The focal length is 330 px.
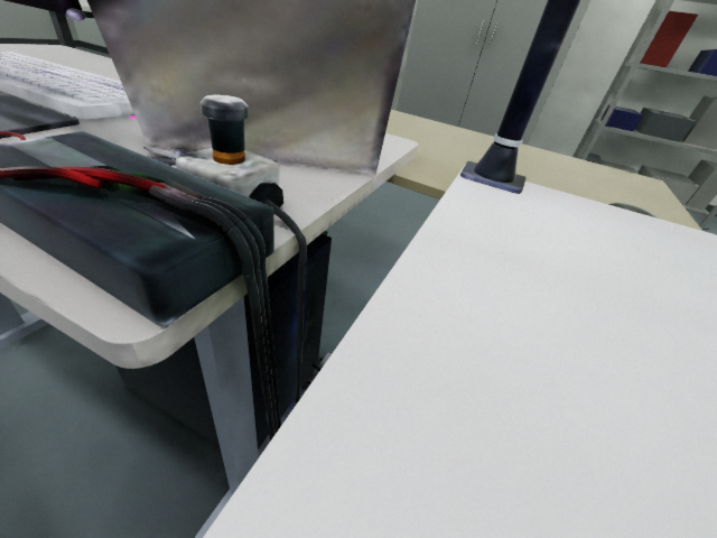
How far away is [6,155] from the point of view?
26.1 cm

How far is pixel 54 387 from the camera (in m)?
0.881

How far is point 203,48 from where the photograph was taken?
0.339 metres

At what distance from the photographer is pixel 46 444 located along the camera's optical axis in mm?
773

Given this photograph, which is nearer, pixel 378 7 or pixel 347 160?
pixel 378 7

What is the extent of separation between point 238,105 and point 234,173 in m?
0.055

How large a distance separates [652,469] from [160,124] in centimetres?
53.0

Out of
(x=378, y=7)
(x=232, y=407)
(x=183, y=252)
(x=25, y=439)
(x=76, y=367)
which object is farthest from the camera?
(x=76, y=367)

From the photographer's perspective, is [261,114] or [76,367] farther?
[76,367]

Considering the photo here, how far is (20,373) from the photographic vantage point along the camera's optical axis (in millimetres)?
897

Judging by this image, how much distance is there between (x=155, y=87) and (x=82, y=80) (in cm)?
33.1

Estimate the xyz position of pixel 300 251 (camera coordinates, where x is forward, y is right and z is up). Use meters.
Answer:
(0.318, -0.056, 0.017)

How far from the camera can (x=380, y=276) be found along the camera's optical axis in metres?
1.480

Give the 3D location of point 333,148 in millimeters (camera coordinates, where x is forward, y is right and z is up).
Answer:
(429, -33, 158)

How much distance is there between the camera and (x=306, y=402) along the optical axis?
140 millimetres

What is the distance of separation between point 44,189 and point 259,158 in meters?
0.164

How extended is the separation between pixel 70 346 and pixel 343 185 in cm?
107.3

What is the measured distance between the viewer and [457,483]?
0.403 feet

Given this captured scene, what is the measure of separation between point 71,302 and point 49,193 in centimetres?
8.1

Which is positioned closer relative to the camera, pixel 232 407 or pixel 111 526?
pixel 232 407

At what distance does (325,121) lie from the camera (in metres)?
0.399

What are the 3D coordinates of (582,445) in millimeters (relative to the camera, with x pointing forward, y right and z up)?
(142, 97, -77)

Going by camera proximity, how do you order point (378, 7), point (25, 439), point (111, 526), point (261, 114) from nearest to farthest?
point (378, 7) → point (261, 114) → point (111, 526) → point (25, 439)
